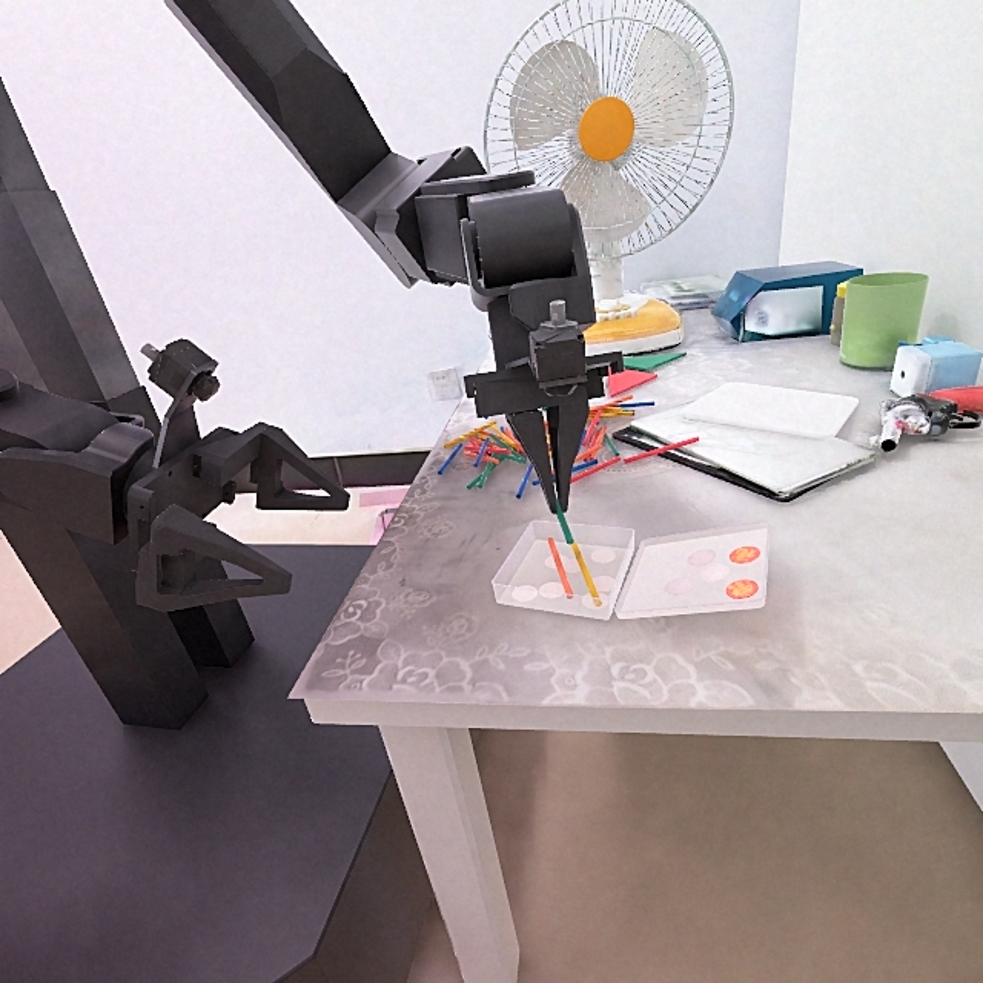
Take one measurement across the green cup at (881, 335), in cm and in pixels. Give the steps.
Physical size ≈ 13.1 cm
Edges: (878, 371), (888, 271)
Size in the image = √((888 − 878)² + (371 − 271)²) = 100 px
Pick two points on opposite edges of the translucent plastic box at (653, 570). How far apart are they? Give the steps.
Physical size ≈ 17.7 cm
Edges: (499, 570), (767, 570)
Size in the image = 767 − 499 = 268 px
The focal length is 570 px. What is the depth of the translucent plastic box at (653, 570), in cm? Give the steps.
Distance = focal length × physical size ÷ size in the image = 570 × 17.7 ÷ 268 = 37.6 cm
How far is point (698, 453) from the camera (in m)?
0.54
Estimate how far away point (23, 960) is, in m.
0.44
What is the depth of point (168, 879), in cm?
48.0
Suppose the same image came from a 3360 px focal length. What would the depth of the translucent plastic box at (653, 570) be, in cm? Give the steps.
Distance = focal length × physical size ÷ size in the image = 3360 × 17.7 ÷ 268 = 221.9 cm
